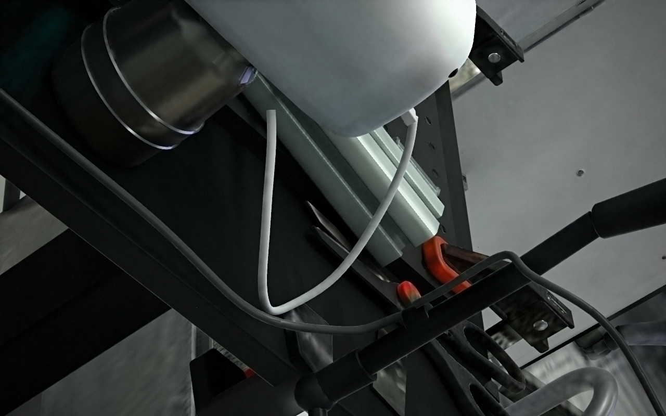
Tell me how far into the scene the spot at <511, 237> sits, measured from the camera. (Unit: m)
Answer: About 1.699 metres.
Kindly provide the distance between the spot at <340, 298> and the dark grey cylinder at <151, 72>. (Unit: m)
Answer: roughly 0.210 metres
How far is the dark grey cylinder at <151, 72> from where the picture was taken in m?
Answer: Maybe 0.897 metres.
